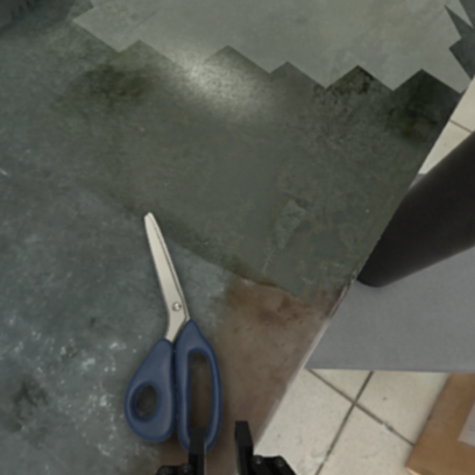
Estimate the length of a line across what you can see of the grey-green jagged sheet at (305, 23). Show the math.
Physical size ~ 40.2 cm
Endpoints: (72, 19), (455, 27)
Size in the image = sqrt((455 - 72)**2 + (27 - 19)**2) = 383 px
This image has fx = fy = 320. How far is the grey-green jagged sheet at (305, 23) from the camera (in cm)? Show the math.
Depth = focal length * physical size / size in the image = 320 * 40.2 / 383 = 33.6 cm
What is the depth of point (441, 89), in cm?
32.4
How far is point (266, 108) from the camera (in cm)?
30.9
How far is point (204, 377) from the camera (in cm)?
23.3
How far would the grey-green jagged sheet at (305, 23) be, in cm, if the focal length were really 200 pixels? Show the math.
Depth = focal length * physical size / size in the image = 200 * 40.2 / 383 = 21.0 cm
